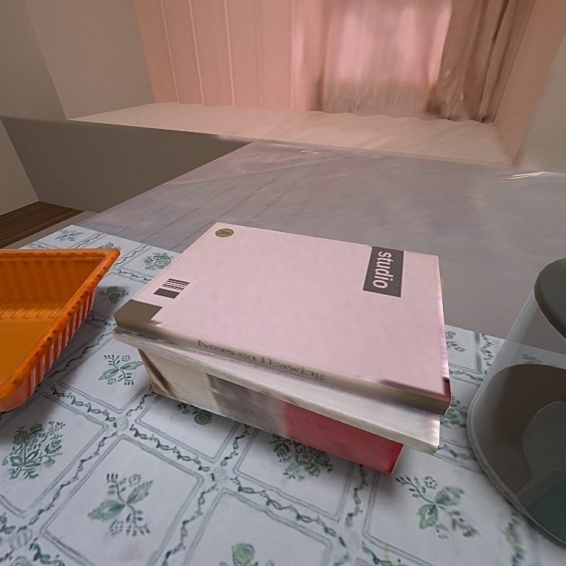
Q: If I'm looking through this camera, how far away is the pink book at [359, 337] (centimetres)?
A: 22.1 cm
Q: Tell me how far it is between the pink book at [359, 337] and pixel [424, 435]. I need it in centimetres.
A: 6.8 cm
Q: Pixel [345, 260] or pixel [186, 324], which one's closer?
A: Pixel [186, 324]
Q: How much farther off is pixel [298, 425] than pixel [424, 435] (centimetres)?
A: 6.8 cm
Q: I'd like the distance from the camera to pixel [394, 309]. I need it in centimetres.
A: 24.5 cm
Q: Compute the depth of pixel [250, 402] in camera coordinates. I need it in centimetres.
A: 25.4 cm
